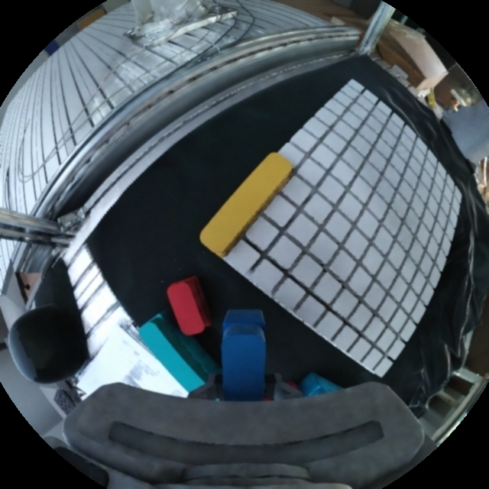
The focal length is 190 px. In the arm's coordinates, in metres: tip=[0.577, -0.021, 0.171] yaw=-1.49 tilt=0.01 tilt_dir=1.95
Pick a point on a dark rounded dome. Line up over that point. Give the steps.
Dark rounded dome: pixel (53, 343)
Where the gripper would land: (245, 339)
Gap right in the image ≈ -0.309 m
Gap up in the image ≈ -0.038 m
Image right, in the arm's axes = (cos(yaw), sin(yaw)) = (cos(-1.49), sin(-1.49)) = (0.081, -0.997)
Image up, in the arm's axes = (-sin(yaw), cos(yaw)) = (0.997, 0.081)
Move = gap right × image right + gap up × image up = -0.309 × (0.081, -0.997) + (-0.038) × (0.997, 0.081) = (-0.063, 0.305) m
Goal = tip + move = (0.577, -0.021) + (-0.063, 0.305) = (0.514, 0.284) m
Distance to move = √((-0.063)² + 0.305²) = 0.311 m
Lined up to begin with (within 0.02 m)? 0.311 ≥ 0.02, so no
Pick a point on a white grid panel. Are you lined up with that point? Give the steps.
White grid panel: pixel (377, 248)
Where the gripper would land: (245, 339)
Gap right in the image ≈ 0.168 m
Gap up in the image ≈ 0.118 m
Image right, in the arm's axes = (cos(yaw), sin(yaw)) = (cos(-1.49), sin(-1.49)) = (0.081, -0.997)
Image up, in the arm's axes = (-sin(yaw), cos(yaw)) = (0.997, 0.081)
Move = gap right × image right + gap up × image up = 0.168 × (0.081, -0.997) + 0.118 × (0.997, 0.081) = (0.131, -0.158) m
Goal = tip + move = (0.577, -0.021) + (0.131, -0.158) = (0.708, -0.179) m
Distance to move = √(0.131² + (-0.158)²) = 0.205 m
Lined up (within 0.02 m)? 0.205 ≥ 0.02, so no
